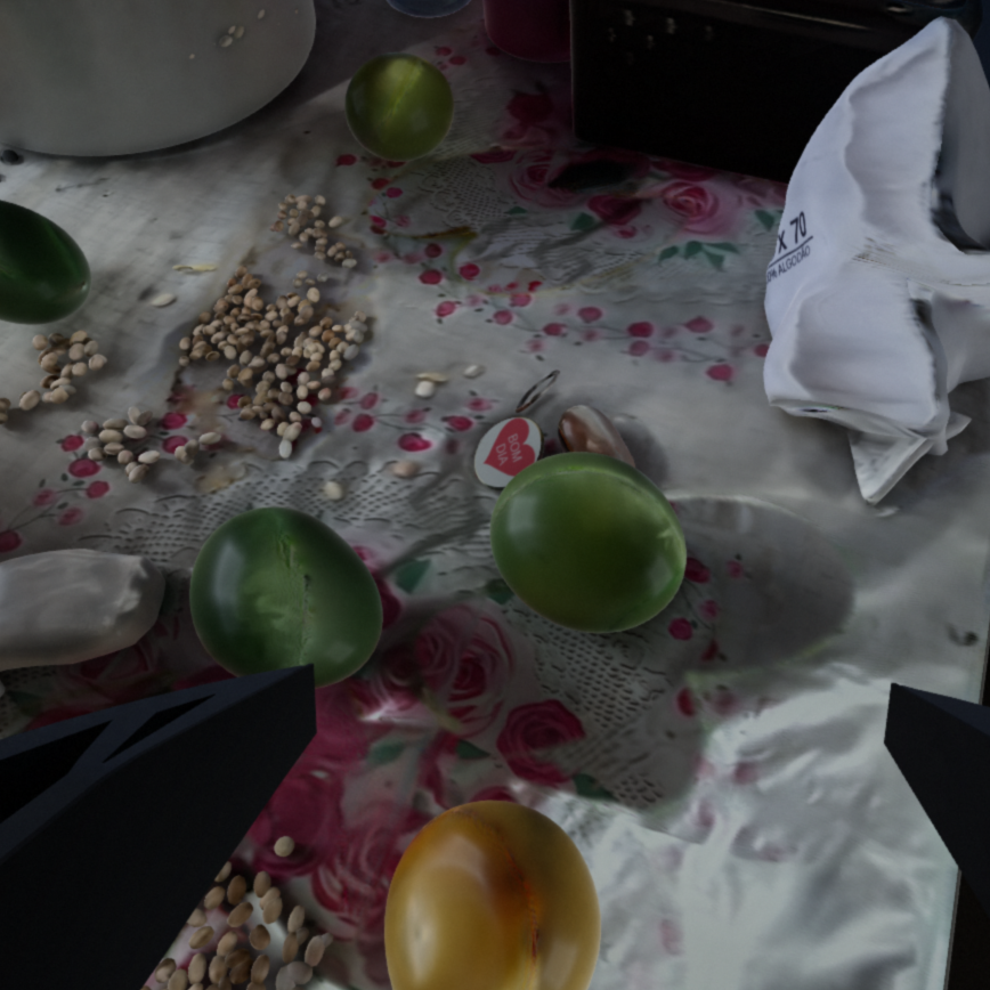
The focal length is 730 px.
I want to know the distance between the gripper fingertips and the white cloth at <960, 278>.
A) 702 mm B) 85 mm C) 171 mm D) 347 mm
D
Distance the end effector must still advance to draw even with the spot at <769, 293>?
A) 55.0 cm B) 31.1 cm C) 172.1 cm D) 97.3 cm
B
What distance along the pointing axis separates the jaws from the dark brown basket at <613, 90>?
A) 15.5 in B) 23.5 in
A
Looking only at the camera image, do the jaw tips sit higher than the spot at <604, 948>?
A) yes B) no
A
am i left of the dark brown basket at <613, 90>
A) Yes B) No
A
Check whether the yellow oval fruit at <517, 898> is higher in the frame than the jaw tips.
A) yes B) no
B
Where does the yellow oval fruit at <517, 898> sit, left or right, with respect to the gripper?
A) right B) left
B
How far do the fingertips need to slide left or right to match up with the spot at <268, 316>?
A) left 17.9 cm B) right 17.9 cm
A
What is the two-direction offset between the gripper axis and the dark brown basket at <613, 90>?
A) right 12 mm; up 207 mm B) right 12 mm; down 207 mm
A
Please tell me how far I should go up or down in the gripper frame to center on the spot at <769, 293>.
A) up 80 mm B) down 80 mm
A
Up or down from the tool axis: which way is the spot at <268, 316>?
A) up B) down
A
